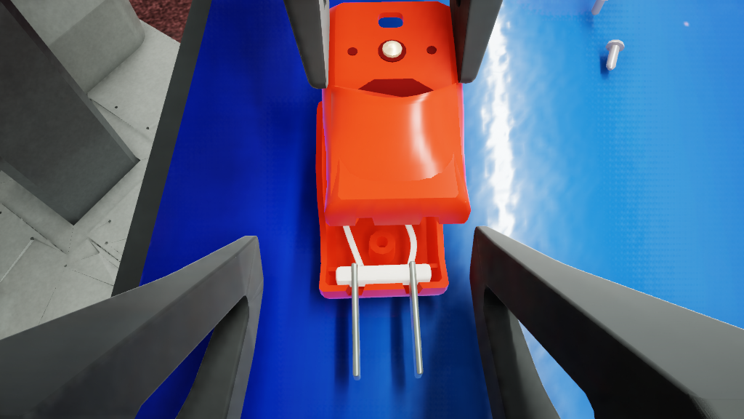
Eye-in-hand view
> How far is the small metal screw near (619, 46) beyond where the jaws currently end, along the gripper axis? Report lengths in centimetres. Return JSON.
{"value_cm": 5.8}
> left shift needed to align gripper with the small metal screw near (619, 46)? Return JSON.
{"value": false}
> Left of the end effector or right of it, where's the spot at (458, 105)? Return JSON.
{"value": "right"}
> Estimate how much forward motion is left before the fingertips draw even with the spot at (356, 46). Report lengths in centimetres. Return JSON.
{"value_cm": 1.7}
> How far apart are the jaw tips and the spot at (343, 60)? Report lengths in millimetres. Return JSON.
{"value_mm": 43}
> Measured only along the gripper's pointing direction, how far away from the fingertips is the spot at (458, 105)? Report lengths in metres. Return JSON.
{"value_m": 0.006}
